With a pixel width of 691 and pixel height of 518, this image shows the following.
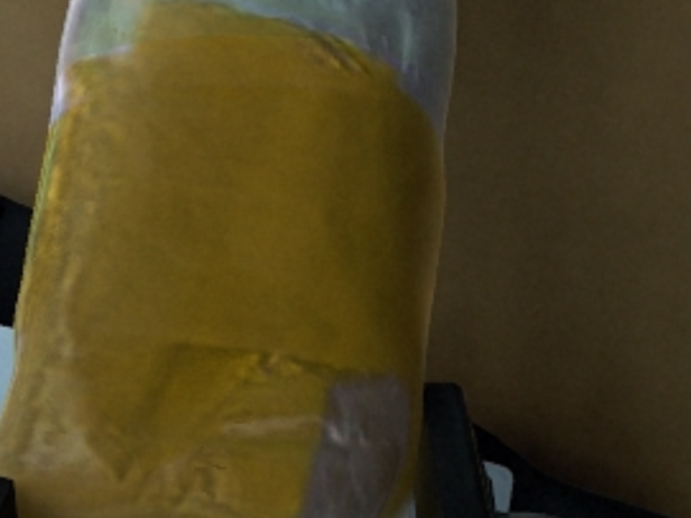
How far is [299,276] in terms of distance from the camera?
12.4 centimetres

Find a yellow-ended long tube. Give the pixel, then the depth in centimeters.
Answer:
(212, 460), 11.4 centimeters

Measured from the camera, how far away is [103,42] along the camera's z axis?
0.452ft

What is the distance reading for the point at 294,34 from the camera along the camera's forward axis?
0.136 m

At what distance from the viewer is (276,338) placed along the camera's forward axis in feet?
0.396

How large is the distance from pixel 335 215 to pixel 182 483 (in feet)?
0.140

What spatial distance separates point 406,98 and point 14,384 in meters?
0.072

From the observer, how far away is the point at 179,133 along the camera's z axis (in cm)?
13.0

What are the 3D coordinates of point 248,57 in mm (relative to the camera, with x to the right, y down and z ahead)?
(-15, -31, 135)

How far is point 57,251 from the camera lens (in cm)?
12.6

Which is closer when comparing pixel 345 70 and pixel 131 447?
pixel 131 447

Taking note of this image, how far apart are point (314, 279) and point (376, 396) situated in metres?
0.018

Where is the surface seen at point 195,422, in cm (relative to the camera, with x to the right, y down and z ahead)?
(-2.0, 2.1, 11.6)

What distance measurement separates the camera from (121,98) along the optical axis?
133mm

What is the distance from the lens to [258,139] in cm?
13.0

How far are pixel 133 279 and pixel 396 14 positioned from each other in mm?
61
